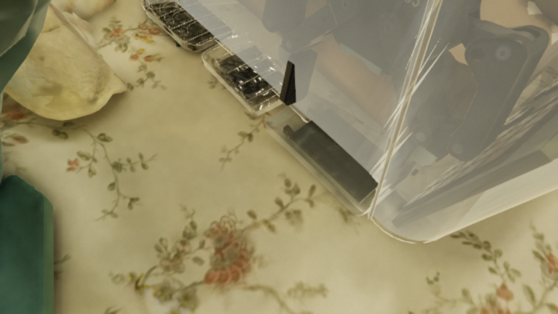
true distance pixel [307, 262] to pixel [126, 244] ... 10.9 cm
pixel [307, 262] distance from lens ... 23.1 cm
pixel [240, 107] camera distance ... 28.0 cm
